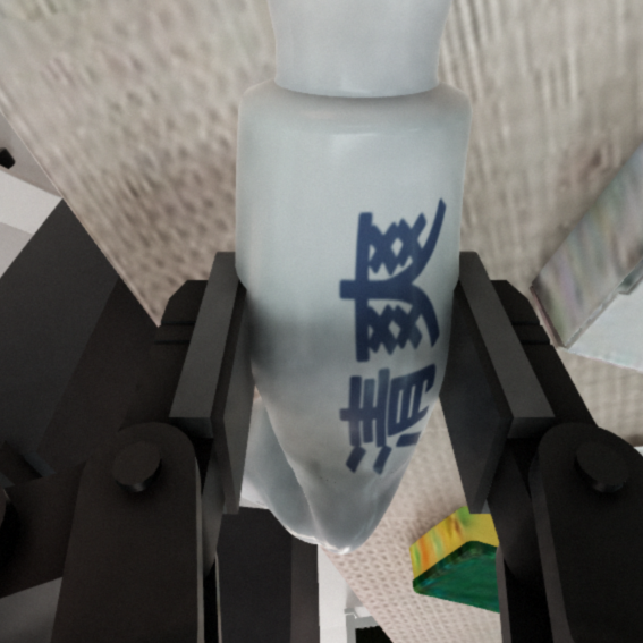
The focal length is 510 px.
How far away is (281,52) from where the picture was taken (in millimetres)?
64

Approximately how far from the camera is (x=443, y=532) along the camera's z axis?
1.201 feet

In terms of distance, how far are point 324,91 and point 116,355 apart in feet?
1.26

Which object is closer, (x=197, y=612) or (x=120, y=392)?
(x=197, y=612)

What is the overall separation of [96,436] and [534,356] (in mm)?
354

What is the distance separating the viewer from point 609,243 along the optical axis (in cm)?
19.3

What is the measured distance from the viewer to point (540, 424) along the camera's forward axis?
66 millimetres

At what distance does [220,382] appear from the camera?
6.8cm

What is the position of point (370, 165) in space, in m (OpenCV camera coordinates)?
(0.006, -0.020, 0.063)

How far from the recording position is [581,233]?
208mm

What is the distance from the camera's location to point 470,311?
0.08m

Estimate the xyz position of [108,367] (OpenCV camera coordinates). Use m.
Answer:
(-0.160, 0.030, 0.395)

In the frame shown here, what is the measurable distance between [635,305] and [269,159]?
17.4 centimetres

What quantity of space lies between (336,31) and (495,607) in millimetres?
423

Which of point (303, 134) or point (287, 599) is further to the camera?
point (287, 599)

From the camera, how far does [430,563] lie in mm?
369

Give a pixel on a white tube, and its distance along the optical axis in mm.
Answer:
(343, 304), 74 mm

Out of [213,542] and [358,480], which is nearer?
[213,542]
